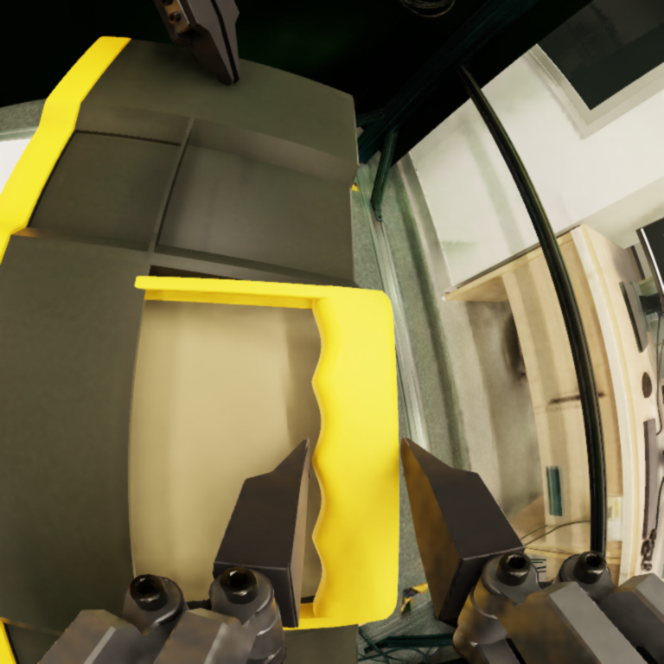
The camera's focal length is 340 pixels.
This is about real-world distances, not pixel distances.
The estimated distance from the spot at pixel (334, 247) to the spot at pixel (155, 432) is 0.099 m.
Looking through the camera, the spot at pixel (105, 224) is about 0.100 m away.
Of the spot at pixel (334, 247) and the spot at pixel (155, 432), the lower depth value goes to the spot at pixel (155, 432).
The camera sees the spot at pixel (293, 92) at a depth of 0.147 m.
